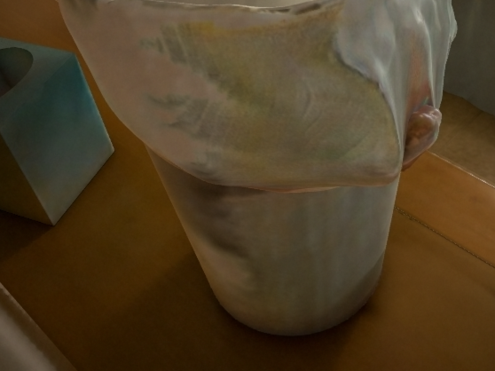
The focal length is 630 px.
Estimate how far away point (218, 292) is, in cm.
51.1
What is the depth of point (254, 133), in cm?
29.5
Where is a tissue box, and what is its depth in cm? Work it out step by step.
Location: (54, 146)
Endpoints: (36, 44), (36, 221)
Size in the image = 221 − 44 = 177 px
Real size ≈ 16.9 cm
Distance from the camera = focal length × real size / size in the image = 630 × 16.9 / 177 = 60.2 cm
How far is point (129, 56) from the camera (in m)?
0.277
